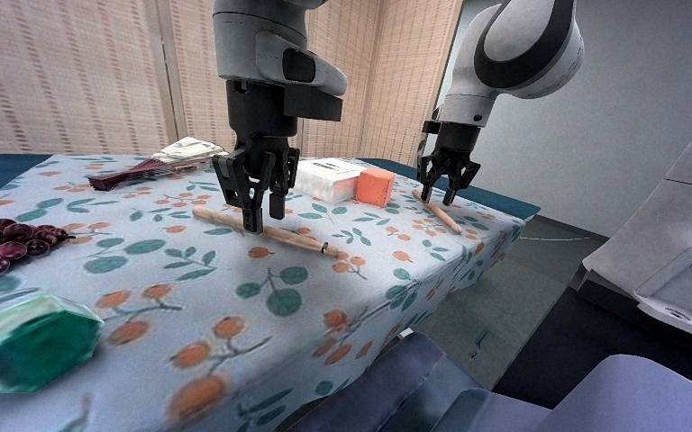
the product box at (343, 191) observed depth:
48.3 centimeters
the green block at (72, 345) depth:
13.5 centimeters
proximity winner the wooden rod at (272, 234) vs the orange block at (376, 194):
the wooden rod
the surface at (68, 24)/the surface at (253, 328) farther from lens:
the surface at (68, 24)
straight-line distance the wooden rod at (272, 234) to the surface at (253, 328):
13.7 centimeters
